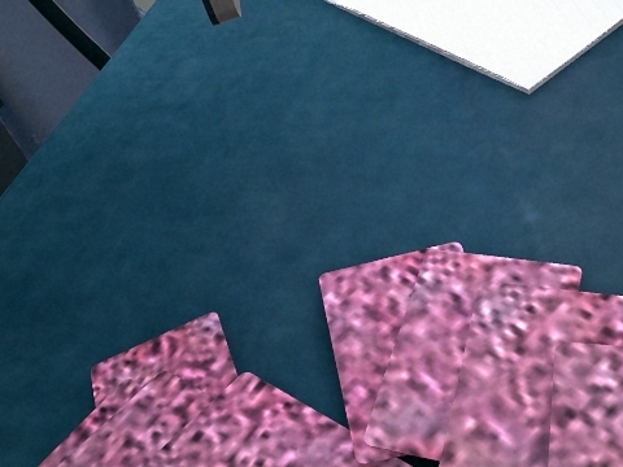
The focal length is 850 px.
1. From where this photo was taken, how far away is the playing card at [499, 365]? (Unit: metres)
0.285
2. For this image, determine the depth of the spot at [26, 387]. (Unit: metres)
0.353
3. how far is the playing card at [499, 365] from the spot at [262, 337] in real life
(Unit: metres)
0.094
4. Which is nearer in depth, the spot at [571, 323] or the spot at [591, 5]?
spot at [571, 323]
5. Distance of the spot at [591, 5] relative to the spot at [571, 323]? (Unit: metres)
0.190
